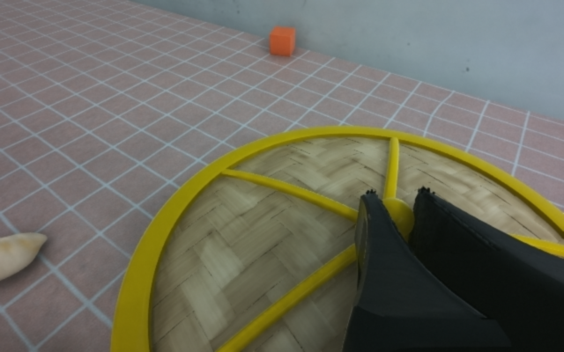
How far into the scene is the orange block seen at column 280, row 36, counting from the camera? 49.7 centimetres
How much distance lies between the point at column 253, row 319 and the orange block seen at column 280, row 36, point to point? 47.2 centimetres
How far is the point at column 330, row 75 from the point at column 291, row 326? 42.5 centimetres
